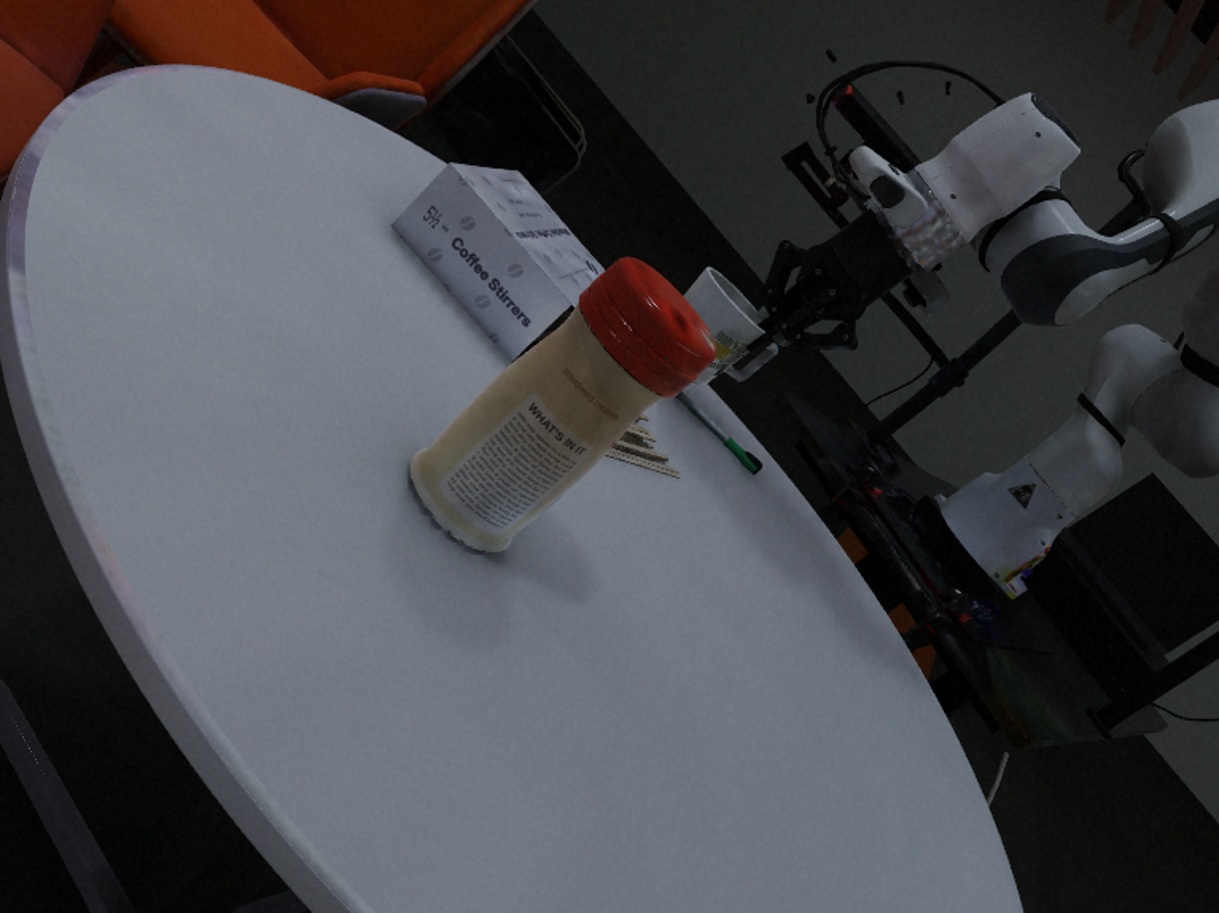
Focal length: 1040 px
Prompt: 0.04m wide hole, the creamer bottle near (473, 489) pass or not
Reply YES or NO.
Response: NO

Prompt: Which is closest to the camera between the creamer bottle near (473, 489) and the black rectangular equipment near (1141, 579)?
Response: creamer bottle

